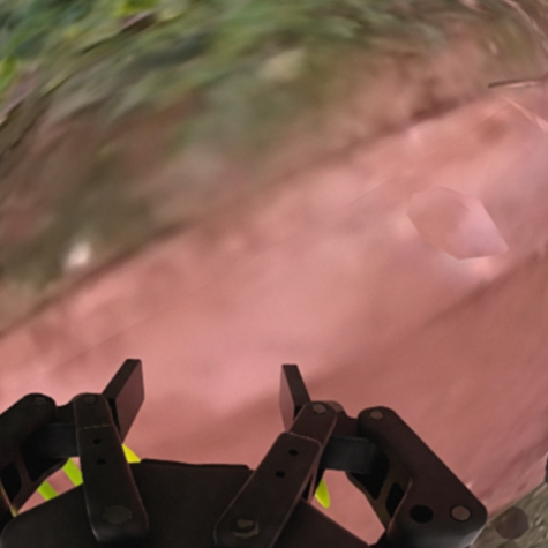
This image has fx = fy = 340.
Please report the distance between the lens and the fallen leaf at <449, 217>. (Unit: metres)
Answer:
0.206 m
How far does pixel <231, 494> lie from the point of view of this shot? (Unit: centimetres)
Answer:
7.0 cm
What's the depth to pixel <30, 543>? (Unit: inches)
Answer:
1.6 in
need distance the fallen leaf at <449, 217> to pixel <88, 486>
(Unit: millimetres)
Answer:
232 mm
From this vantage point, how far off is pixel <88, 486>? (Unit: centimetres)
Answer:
5.7 cm
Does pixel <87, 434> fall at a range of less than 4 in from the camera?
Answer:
yes
